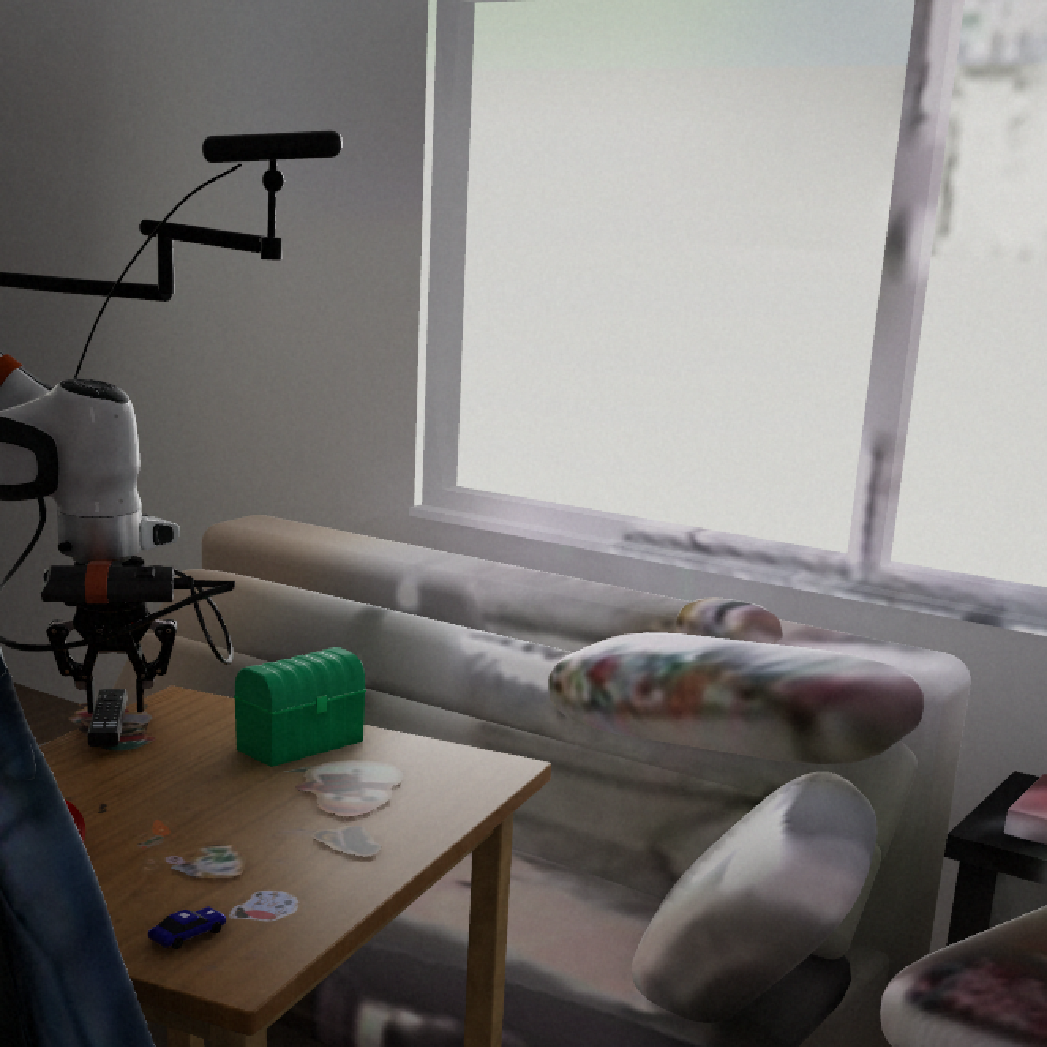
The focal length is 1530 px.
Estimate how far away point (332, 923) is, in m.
1.289
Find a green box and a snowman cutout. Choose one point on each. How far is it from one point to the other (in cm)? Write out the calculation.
Green box: pixel (280, 714), depth ≈ 160.3 cm
Snowman cutout: pixel (341, 785), depth ≈ 156.9 cm
Difference in the image plane ≈ 9.8 cm
Depth difference = 160.3 - 156.9 = 3.4 cm
Distance = √(difference in the image plane² + depth difference²) = √(9.8² + 3.4²) = 10.4 cm
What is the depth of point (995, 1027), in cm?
180.1
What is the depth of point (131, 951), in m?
1.231
